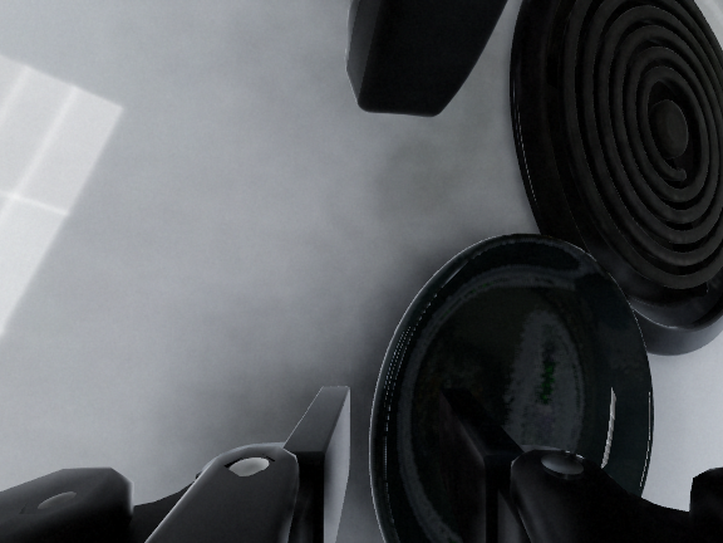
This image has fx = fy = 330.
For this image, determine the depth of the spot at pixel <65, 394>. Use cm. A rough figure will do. 8 centimetres
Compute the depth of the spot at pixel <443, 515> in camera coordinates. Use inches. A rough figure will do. 4 inches
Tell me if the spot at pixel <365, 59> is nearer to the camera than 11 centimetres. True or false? true
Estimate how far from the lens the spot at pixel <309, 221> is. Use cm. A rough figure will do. 11 centimetres
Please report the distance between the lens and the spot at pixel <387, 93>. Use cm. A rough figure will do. 7 centimetres
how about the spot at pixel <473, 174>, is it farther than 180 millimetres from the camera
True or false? false
